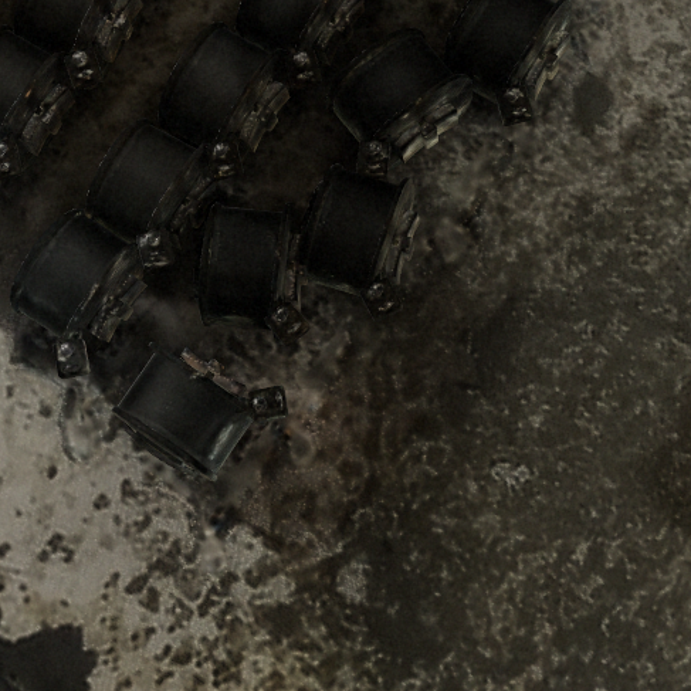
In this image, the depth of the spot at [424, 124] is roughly 62.0 cm.
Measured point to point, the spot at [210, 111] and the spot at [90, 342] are 6.6 cm apart.
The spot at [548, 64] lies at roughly 62.3 cm from the camera.
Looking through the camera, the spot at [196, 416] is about 59.9 cm away.
